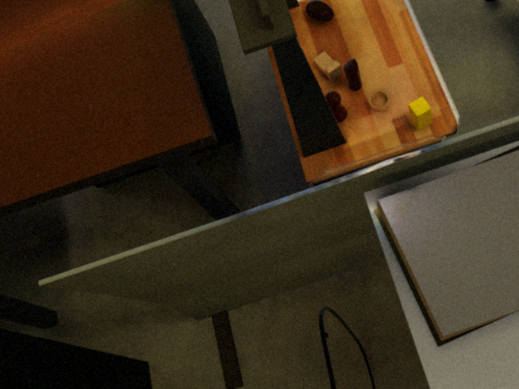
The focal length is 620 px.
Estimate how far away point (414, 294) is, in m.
0.840
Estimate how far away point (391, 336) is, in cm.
150.9
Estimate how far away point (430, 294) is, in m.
0.828
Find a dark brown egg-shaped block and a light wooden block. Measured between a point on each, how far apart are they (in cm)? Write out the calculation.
Dark brown egg-shaped block: pixel (320, 9), depth ≈ 121.8 cm
Light wooden block: pixel (336, 71), depth ≈ 117.4 cm
Difference across the image ≈ 13.3 cm
Depth difference = 121.8 - 117.4 = 4.4 cm
Straight-line distance = √(difference across the image² + depth difference²) = √(13.3² + 4.4²) = 14.0 cm
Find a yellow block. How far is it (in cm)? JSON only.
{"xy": [416, 115], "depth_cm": 106.8}
